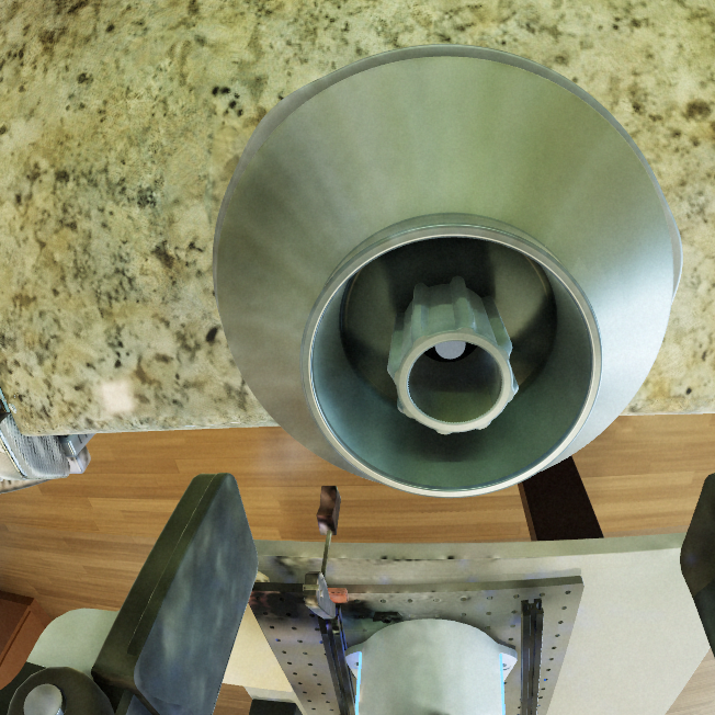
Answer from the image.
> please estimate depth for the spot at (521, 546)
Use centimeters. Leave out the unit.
42.3
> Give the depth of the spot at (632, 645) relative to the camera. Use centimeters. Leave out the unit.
45.6
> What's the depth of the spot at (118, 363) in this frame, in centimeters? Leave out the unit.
29.9
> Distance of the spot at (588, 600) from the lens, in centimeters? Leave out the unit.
42.7
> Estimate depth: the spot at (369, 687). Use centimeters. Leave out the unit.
40.7
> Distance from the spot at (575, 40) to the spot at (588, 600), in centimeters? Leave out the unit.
48.7
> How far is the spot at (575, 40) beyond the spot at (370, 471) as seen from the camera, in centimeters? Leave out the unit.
9.2
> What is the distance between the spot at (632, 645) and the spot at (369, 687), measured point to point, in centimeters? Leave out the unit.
32.4
